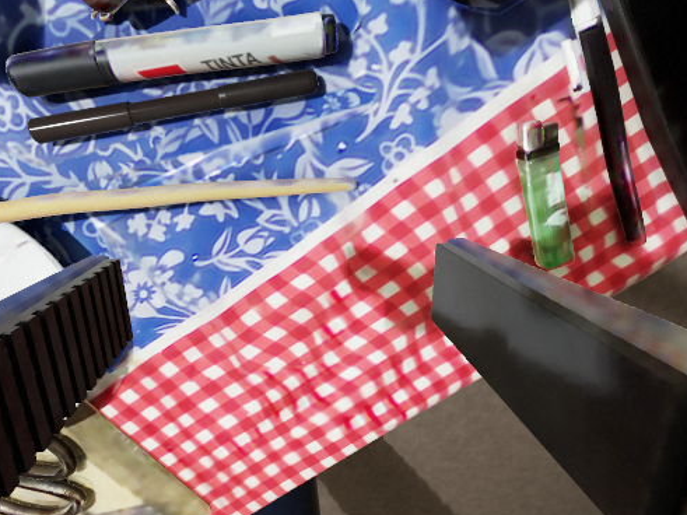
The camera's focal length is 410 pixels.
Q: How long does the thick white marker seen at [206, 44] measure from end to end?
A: 14.3 cm
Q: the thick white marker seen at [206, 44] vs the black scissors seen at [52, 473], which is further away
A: The black scissors
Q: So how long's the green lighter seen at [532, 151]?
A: 8.2 cm
